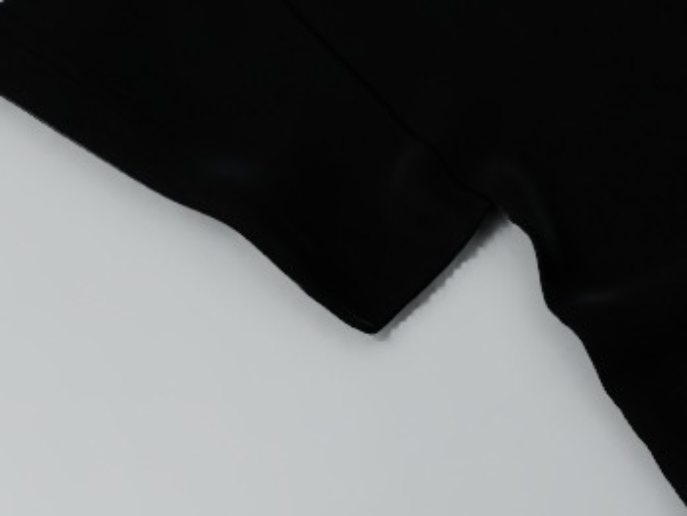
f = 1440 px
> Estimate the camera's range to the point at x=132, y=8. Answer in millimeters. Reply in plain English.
Looks like 486 millimeters.
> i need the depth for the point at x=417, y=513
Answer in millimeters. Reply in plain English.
I'd say 400 millimeters.
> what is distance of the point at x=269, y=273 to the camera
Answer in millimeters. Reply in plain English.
The depth is 441 millimeters.
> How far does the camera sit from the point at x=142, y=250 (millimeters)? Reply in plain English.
Looks like 446 millimeters.
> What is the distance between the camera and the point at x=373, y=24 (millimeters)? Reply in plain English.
Close to 489 millimeters.
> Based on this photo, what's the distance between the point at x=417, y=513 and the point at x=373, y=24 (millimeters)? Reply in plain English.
174 millimeters or so.
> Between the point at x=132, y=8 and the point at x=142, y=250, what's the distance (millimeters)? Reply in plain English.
approx 90 millimeters
